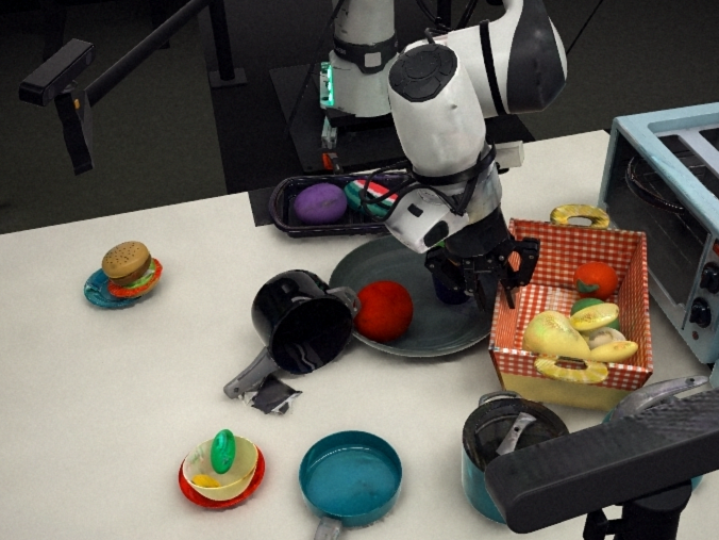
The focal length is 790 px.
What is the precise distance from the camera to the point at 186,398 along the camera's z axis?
99.0 cm

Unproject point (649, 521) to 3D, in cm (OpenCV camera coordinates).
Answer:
(15.7, 13.6, 42.6)

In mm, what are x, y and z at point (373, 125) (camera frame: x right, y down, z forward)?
(29, -287, 1565)

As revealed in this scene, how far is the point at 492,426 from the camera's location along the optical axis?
0.82 metres

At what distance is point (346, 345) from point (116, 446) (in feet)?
1.03

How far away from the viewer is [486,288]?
111.6cm

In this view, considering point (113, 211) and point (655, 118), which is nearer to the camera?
point (655, 118)

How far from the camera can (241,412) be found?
96.9cm

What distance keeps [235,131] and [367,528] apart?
0.99m

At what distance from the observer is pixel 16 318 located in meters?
1.12

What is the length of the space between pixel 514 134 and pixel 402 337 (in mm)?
669

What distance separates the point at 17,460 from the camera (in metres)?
0.93

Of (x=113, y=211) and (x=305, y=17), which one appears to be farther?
(x=113, y=211)

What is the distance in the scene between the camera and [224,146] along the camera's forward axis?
156.6 centimetres

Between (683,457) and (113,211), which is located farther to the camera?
(113,211)

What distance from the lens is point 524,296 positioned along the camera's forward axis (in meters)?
1.11

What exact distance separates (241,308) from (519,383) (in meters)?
0.41
